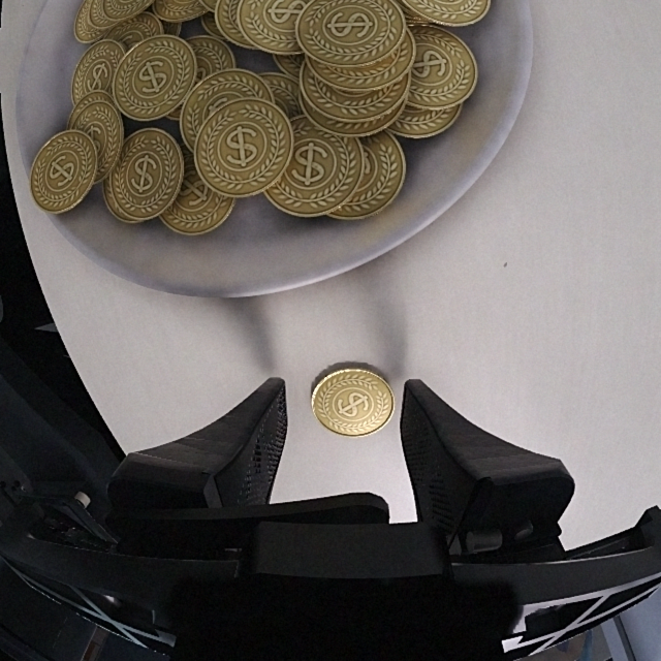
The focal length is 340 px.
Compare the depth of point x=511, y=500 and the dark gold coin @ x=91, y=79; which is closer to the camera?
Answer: Point x=511, y=500
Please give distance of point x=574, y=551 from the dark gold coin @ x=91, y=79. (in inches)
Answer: Approximately 8.5in
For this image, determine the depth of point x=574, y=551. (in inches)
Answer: Approximately 2.1in
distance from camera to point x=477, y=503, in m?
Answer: Approximately 0.053m
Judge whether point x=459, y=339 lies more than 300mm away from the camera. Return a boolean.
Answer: False
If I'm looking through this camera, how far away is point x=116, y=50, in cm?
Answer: Approximately 7.9cm
